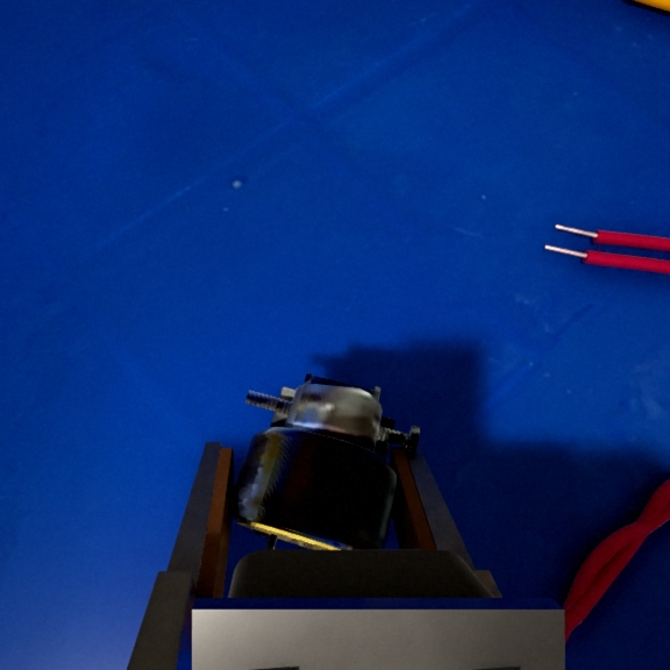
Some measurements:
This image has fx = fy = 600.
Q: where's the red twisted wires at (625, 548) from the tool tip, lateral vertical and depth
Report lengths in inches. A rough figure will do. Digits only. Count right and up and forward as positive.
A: (4, -2, 1)
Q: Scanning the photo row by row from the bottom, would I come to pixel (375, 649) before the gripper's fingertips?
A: yes
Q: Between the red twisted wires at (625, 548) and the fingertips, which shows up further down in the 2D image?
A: the red twisted wires at (625, 548)
